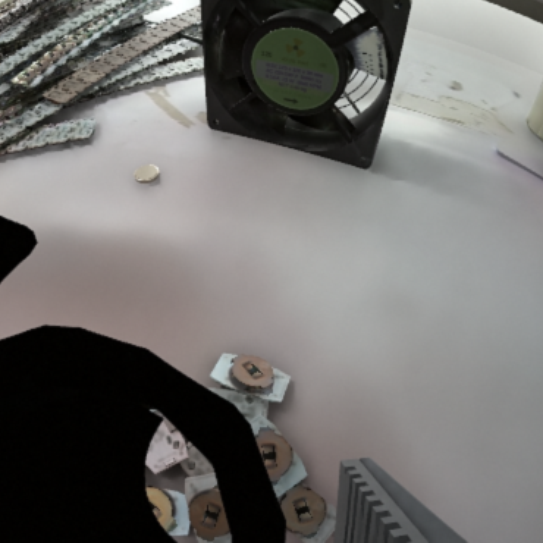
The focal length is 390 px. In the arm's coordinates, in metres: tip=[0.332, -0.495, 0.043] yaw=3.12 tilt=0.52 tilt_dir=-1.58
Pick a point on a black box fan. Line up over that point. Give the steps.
Black box fan: at (283, 52)
Spot straight below the gripper: (220, 512)
Offset right in the image: about 0.032 m
Offset up in the image: about 0.220 m
Image right, in the arm's axes = (cos(yaw), sin(yaw)) = (cos(3.12), sin(3.12)) = (-1.000, 0.022)
Image up, in the arm's axes = (-sin(yaw), cos(yaw)) = (-0.022, -1.000)
Move = offset right * image right + offset up * image up = 0.032 * (-1.000, 0.022) + 0.220 * (-0.022, -1.000) = (-0.037, -0.219) m
Goal = tip + move = (0.332, -0.495) + (-0.037, -0.219) = (0.295, -0.714) m
Distance to move = sqrt((-0.037)^2 + (-0.219)^2) = 0.222 m
Lined up before the move (within 0.02 m)? 0.222 >= 0.02, so no
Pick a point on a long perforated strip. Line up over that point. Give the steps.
Long perforated strip: at (104, 21)
Spot straight below the gripper: (220, 512)
Offset right in the image: about -0.139 m
Offset up in the image: about 0.413 m
Image right, in the arm's axes = (cos(yaw), sin(yaw)) = (cos(3.12), sin(3.12)) = (-1.000, 0.022)
Image up, in the arm's axes = (-sin(yaw), cos(yaw)) = (-0.022, -1.000)
Move = offset right * image right + offset up * image up = -0.139 * (-1.000, 0.022) + 0.413 * (-0.022, -1.000) = (0.130, -0.416) m
Goal = tip + move = (0.332, -0.495) + (0.130, -0.416) = (0.462, -0.911) m
Distance to move = sqrt(0.130^2 + (-0.416)^2) = 0.436 m
Lined up before the move (within 0.02 m)? 0.436 >= 0.02, so no
